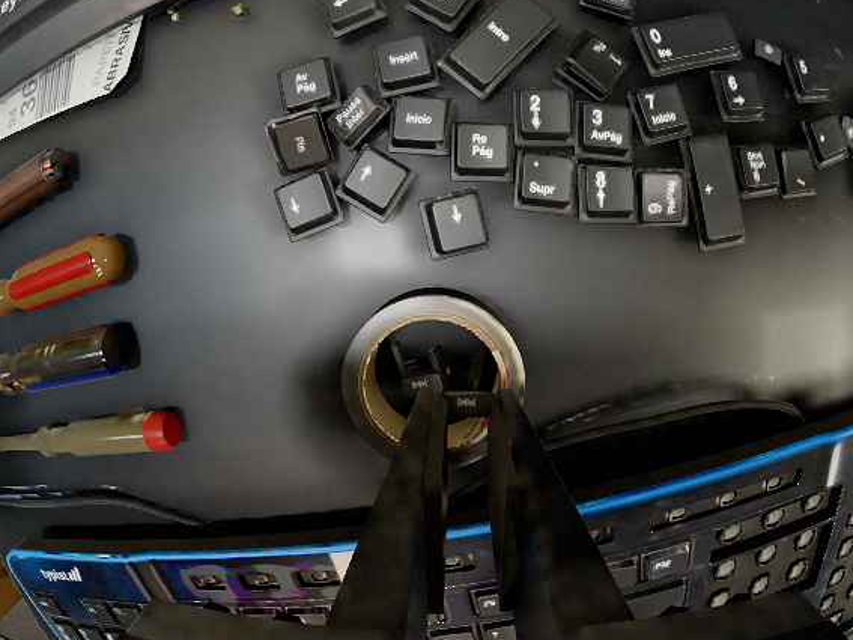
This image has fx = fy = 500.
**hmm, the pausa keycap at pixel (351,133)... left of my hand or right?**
Left.

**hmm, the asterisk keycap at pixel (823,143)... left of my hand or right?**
Right.

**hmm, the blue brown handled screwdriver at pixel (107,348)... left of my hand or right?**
Left.

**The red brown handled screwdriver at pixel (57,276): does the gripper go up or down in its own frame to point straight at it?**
Up.

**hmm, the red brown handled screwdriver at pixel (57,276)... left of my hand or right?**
Left.

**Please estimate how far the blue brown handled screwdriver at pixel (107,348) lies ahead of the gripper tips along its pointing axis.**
0.012m.

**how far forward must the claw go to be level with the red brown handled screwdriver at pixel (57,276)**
0.010m.

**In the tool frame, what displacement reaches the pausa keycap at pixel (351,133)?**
Left by 0.032m; up by 0.084m; forward by 0.017m.

